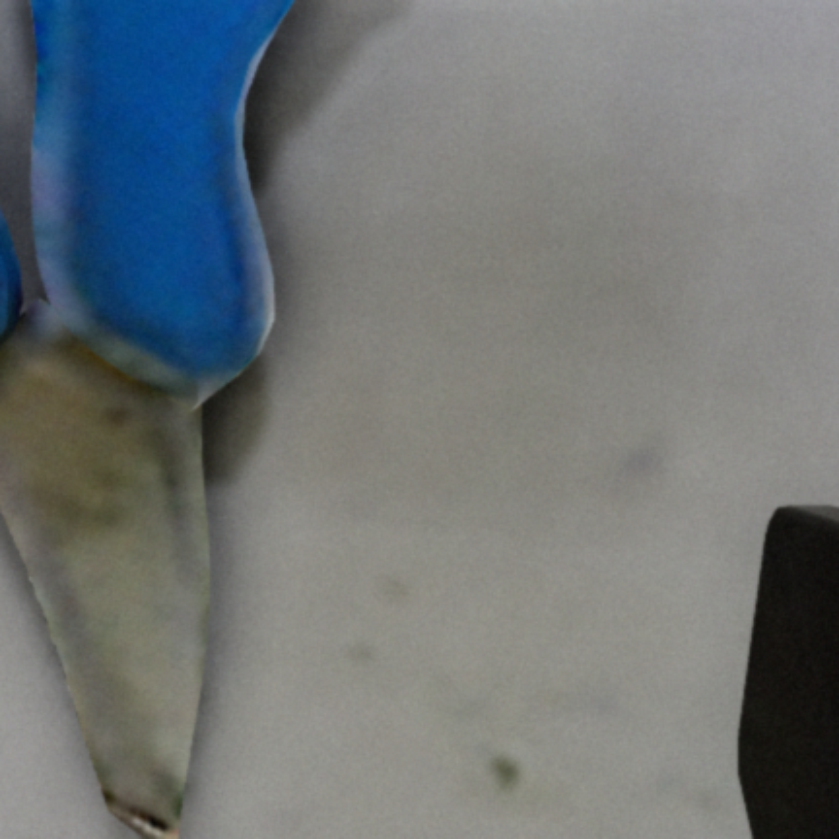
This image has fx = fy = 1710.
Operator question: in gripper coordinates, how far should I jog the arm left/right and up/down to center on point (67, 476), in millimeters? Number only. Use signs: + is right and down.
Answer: -11, 13
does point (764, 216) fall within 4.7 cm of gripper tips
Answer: no
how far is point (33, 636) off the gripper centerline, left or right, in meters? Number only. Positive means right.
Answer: -0.015
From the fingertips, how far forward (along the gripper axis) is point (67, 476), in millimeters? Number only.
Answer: 42
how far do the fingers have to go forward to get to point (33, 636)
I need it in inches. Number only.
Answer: 1.9
